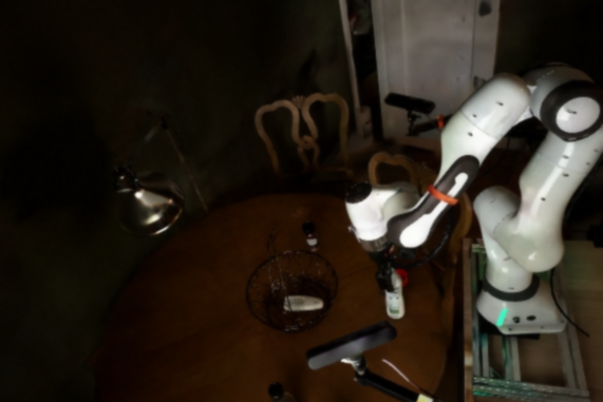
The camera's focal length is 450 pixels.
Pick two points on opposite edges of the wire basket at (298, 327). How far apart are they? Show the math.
Physical size ~ 28.5 cm
Opposite edges: (268, 325), (310, 252)
Apparent size = sqrt((310 - 268)**2 + (325 - 252)**2) = 84 px
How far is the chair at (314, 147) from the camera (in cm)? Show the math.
Physical size ~ 41.3 cm
Opposite edges: (268, 153), (347, 144)
Apparent size = sqrt((347 - 268)**2 + (153 - 144)**2) = 80 px
Distance = focal length * physical size / apparent size = 450 * 41.3 / 80 = 232.3 cm
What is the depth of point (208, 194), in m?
2.187
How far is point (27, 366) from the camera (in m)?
1.560
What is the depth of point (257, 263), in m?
1.704
